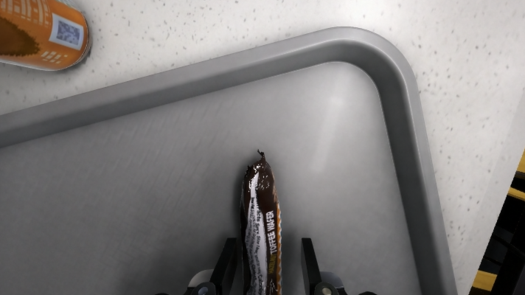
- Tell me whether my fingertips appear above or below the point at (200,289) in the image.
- Above
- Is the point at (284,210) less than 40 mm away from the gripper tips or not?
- Yep
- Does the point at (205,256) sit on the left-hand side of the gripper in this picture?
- Yep
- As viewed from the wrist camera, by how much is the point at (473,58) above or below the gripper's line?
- Up by 146 mm
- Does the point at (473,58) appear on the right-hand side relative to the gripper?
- Yep
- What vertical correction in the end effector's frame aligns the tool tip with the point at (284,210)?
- Up by 19 mm
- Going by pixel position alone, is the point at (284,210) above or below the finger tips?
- Above
